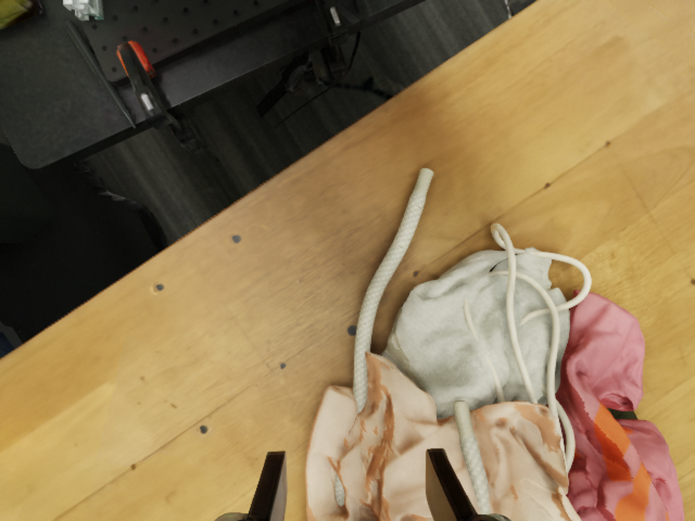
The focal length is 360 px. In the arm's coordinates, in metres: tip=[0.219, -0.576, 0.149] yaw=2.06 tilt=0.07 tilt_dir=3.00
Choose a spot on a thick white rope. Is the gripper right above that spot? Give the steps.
Thick white rope: pixel (419, 192)
Where the gripper would land: (344, 351)
Error right in the picture ≈ 0.065 m
Error up in the picture ≈ 0.141 m
Picture right, in the arm's axes = (cos(yaw), sin(yaw)) = (cos(2.06), sin(2.06)) = (-0.470, 0.883)
Picture up, in the arm's axes = (-sin(yaw), cos(yaw)) = (-0.883, -0.470)
Move = error right × picture right + error up × picture up = 0.065 × (-0.470, 0.883) + 0.141 × (-0.883, -0.470) = (-0.155, -0.009) m
Goal = tip + move = (0.219, -0.576) + (-0.155, -0.009) = (0.064, -0.585) m
Distance to move = √((-0.155)² + (-0.009)²) = 0.155 m
Lined up (within 0.02 m)? 0.155 ≥ 0.02, so no
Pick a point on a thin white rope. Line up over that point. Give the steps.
Thin white rope: pixel (551, 402)
Where the gripper would land: (344, 351)
Error right in the picture ≈ 0.149 m
Error up in the picture ≈ -0.020 m
Picture right, in the arm's axes = (cos(yaw), sin(yaw)) = (cos(2.06), sin(2.06)) = (-0.470, 0.883)
Picture up, in the arm's axes = (-sin(yaw), cos(yaw)) = (-0.883, -0.470)
Move = error right × picture right + error up × picture up = 0.149 × (-0.470, 0.883) + (-0.020) × (-0.883, -0.470) = (-0.052, 0.141) m
Goal = tip + move = (0.219, -0.576) + (-0.052, 0.141) = (0.167, -0.435) m
Distance to move = √((-0.052)² + 0.141²) = 0.150 m
Lined up before moving (within 0.02 m)? 0.150 ≥ 0.02, so no
